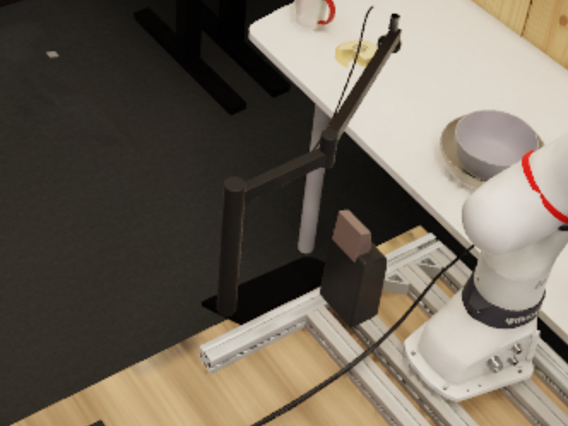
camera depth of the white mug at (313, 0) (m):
2.56
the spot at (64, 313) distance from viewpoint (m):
2.90
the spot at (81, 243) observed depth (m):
3.08
